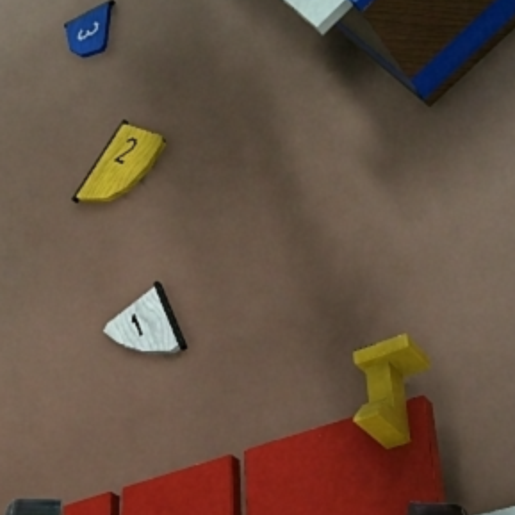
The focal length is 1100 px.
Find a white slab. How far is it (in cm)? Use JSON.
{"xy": [152, 319], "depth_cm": 76.7}
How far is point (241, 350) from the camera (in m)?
0.713
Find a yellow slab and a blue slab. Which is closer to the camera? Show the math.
Yellow slab: pixel (127, 152), depth ≈ 86.5 cm
Blue slab: pixel (84, 36), depth ≈ 97.3 cm
Compare the depths: 86.5 < 97.3
Closer to the camera: yellow slab
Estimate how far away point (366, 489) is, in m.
0.505
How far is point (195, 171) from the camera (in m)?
0.815
